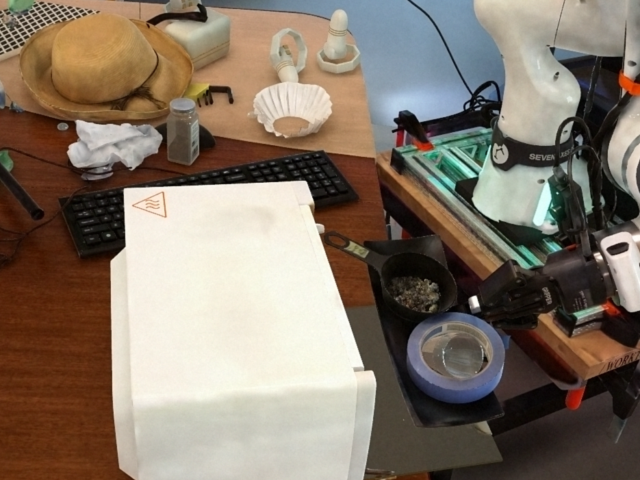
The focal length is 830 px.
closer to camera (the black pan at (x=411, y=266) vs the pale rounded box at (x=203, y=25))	the black pan
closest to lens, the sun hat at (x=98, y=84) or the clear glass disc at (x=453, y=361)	the clear glass disc
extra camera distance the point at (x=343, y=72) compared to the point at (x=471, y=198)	0.37 meters
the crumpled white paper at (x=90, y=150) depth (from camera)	1.37 meters
